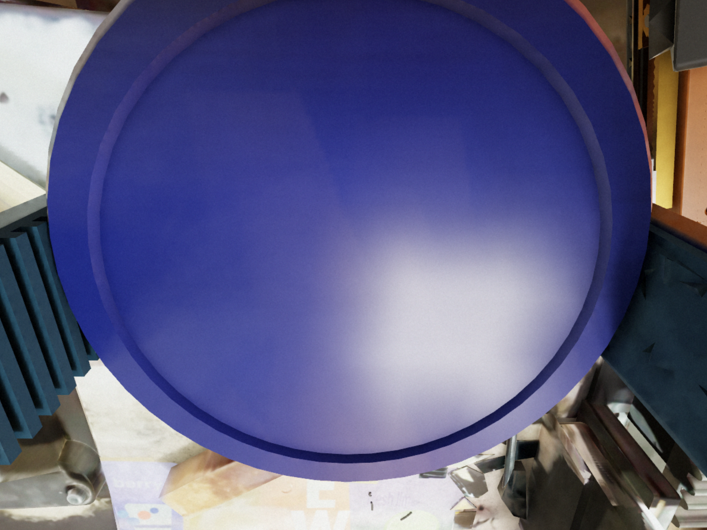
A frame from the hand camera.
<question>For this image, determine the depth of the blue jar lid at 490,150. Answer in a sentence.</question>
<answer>Seen from the camera, the blue jar lid at 490,150 lies at a depth of 52mm.</answer>
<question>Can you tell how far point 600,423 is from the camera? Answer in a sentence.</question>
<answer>The distance from the camera to point 600,423 comes out to 381mm.</answer>
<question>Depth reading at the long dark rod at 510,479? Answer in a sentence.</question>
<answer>Judging by eye, the long dark rod at 510,479 is 433mm from the camera.</answer>
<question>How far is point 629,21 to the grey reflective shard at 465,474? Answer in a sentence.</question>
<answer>The distance of point 629,21 from the grey reflective shard at 465,474 is about 412mm.</answer>
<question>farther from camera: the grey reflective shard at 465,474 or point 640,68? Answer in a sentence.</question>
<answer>Between the grey reflective shard at 465,474 and point 640,68, the object deeper in the scene is the grey reflective shard at 465,474.</answer>
